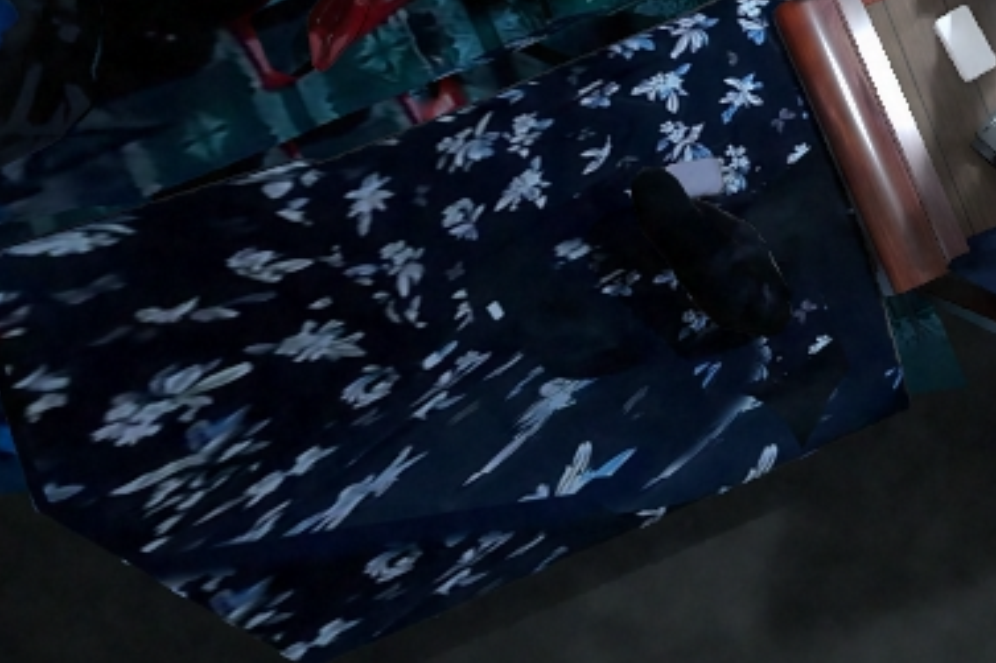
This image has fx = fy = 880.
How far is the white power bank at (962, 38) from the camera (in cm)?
147.9
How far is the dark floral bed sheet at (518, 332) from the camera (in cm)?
168.7
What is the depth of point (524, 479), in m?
1.62
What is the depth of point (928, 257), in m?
1.49
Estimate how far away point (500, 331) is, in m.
1.61
